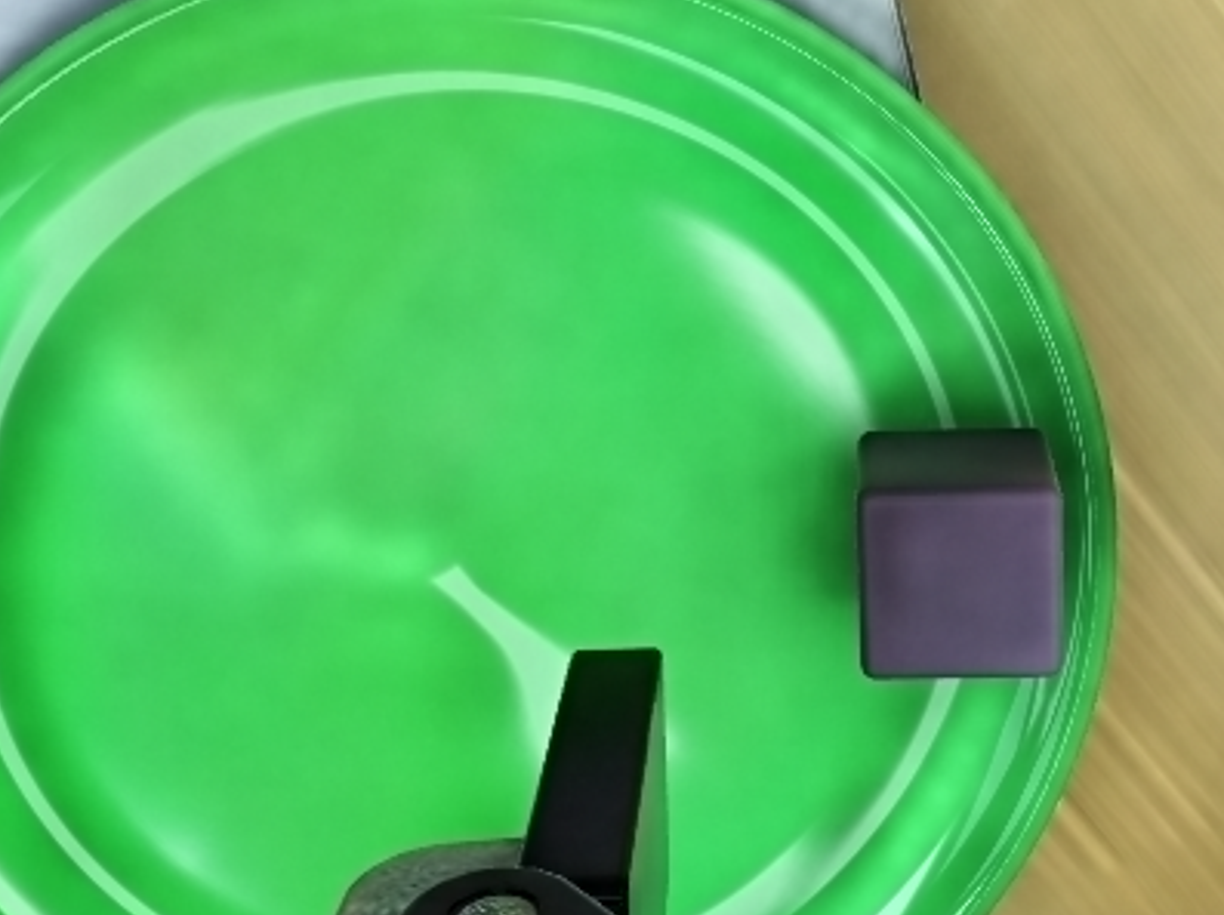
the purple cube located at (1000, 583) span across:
2.6 cm
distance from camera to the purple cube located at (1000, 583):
22.4 cm
